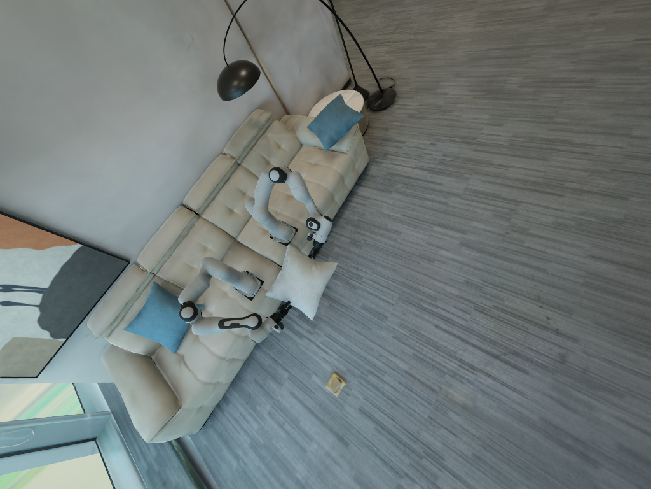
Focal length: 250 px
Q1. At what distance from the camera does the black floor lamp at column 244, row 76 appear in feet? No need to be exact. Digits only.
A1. 6

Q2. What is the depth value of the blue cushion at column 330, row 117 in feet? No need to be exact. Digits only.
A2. 7

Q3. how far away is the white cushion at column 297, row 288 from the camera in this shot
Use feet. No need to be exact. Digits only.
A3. 6

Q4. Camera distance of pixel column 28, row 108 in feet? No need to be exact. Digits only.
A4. 5

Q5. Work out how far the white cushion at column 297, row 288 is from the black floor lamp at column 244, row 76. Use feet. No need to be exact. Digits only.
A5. 5

